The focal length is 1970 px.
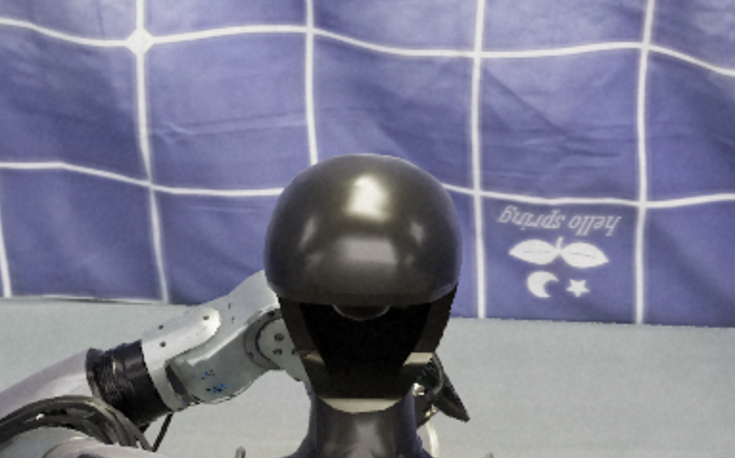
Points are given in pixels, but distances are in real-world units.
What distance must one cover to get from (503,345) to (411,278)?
0.840 m

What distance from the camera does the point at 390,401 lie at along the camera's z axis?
1104 mm

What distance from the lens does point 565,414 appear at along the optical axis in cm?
178.4

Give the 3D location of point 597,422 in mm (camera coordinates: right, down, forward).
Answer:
(208, 175, 1776)

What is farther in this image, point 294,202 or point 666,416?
point 666,416

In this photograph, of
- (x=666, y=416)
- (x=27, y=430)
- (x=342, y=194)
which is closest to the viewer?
(x=342, y=194)

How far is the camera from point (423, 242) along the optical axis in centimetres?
104.7

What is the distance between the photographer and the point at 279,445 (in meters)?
1.731

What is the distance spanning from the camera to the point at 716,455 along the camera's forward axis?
1.743 meters

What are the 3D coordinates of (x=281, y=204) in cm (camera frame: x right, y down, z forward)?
(-4.7, -1.4, 108.1)

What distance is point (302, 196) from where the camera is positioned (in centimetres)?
106.5

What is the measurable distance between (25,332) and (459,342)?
410 mm

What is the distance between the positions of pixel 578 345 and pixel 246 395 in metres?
0.325

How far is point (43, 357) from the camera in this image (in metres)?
1.827

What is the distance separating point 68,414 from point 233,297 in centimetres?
13.5

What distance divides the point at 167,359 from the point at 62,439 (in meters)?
0.100

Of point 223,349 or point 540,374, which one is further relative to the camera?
point 540,374

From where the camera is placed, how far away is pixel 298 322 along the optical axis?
1146 millimetres

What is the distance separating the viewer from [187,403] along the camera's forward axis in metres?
1.325

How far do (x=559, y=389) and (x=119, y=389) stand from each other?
611mm

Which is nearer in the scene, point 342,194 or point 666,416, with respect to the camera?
point 342,194

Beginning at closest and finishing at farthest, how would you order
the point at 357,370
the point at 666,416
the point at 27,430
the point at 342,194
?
the point at 342,194 < the point at 357,370 < the point at 27,430 < the point at 666,416

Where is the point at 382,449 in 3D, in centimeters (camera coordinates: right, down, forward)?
(0.9, 12.3, 110.1)
